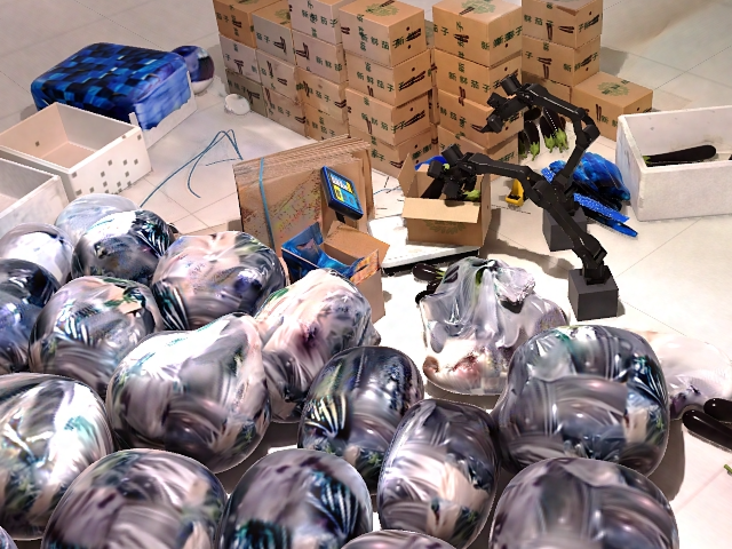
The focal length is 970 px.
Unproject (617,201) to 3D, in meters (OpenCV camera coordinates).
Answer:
(1.014, -0.293, 3.910)

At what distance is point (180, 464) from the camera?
2629 millimetres

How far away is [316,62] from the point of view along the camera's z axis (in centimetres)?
431.3

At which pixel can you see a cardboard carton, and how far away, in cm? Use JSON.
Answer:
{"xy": [381, 21], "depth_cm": 385.5}

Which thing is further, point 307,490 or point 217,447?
point 217,447

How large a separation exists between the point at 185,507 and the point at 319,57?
2.366m

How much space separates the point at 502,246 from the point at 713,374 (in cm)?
103.5

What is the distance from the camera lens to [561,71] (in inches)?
172.92

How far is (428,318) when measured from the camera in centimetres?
326.6

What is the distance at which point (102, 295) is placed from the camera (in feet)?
10.203

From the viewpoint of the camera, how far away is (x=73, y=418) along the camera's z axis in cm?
278.9

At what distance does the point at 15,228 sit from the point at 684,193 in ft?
8.519

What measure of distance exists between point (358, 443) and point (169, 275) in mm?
906

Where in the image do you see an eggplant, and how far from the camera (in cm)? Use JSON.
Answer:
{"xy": [534, 137], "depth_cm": 434.3}

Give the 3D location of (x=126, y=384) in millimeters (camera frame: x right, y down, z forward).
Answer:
(-704, 324, 2842)

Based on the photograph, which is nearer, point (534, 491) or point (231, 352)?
point (534, 491)

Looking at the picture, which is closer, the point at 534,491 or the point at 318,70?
the point at 534,491

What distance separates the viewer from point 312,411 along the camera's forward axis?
9.403 feet

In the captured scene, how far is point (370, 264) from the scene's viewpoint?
3358 mm
